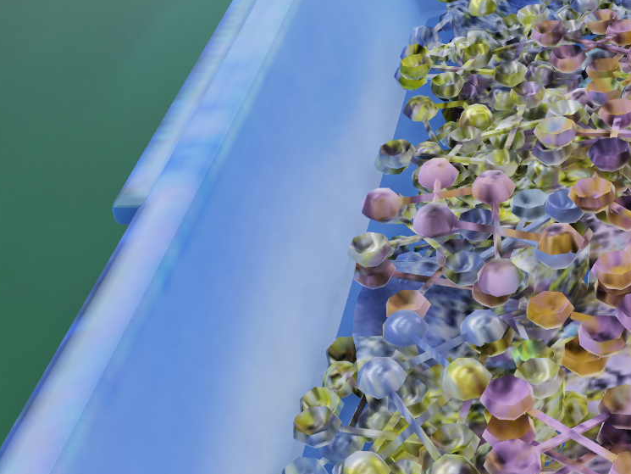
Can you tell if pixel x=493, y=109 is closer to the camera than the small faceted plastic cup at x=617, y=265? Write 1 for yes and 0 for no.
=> 0
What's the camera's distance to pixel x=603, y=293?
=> About 9.4 in.
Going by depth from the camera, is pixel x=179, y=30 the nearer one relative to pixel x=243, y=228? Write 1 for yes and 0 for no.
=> 0
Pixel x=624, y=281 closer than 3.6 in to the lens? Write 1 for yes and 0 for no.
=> 0
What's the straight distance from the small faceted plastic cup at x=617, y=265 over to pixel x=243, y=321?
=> About 2.9 in.
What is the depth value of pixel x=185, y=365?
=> About 8.8 in.
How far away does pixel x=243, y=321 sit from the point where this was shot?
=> About 9.7 in.
